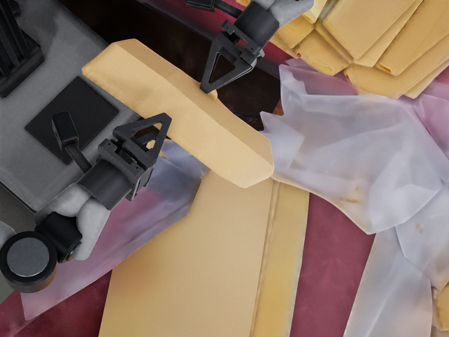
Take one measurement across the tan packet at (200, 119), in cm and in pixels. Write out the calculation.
Actual span: about 29.9 cm
Edge pixels: (105, 49), (272, 173)
Apparent span = sqrt((272 - 105)^2 + (173 - 49)^2) = 208 px
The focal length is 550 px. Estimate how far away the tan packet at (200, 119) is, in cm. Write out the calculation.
Depth = focal length * actual span / apparent span = 550 * 29.9 / 208 = 79.1 cm
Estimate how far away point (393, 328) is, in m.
1.05
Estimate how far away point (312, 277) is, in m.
1.13
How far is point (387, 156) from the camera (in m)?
1.08
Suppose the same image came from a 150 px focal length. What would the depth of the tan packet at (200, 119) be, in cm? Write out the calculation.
Depth = focal length * actual span / apparent span = 150 * 29.9 / 208 = 21.6 cm
